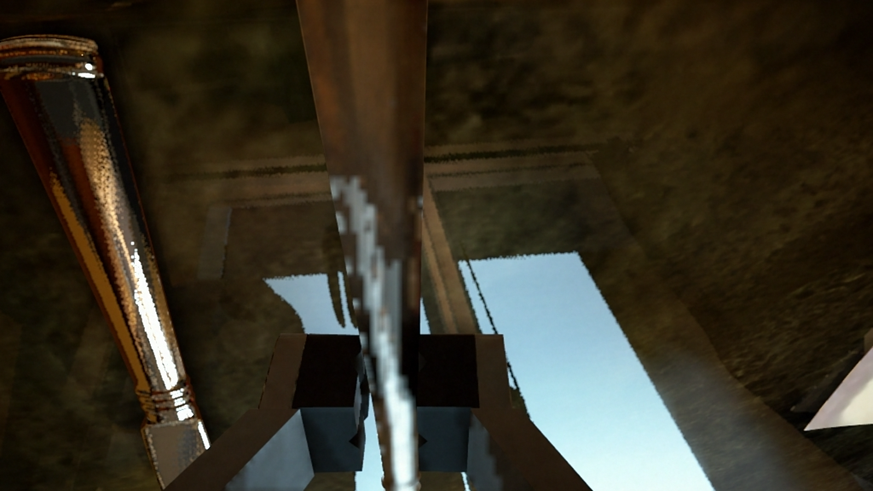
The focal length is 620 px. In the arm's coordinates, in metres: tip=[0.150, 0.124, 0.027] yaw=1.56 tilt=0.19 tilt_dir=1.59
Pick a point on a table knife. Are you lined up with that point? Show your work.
Table knife: pixel (67, 122)
Where the gripper would land: (364, 188)
Gap right in the image: about -0.058 m
Gap up in the image: about 0.028 m
Image right, in the arm's axes = (cos(yaw), sin(yaw)) = (cos(1.56), sin(1.56)) = (0.011, 1.000)
Image up, in the arm's axes = (-sin(yaw), cos(yaw)) = (-1.000, 0.011)
Move = gap right * image right + gap up * image up = -0.058 * (0.011, 1.000) + 0.028 * (-1.000, 0.011) = (-0.029, -0.058) m
Target = tip + move = (0.150, 0.124) + (-0.029, -0.058) = (0.121, 0.066) m
Distance to move = sqrt((-0.029)^2 + (-0.058)^2) = 0.065 m
Lined up (within 0.02 m)? 0.065 >= 0.02, so no
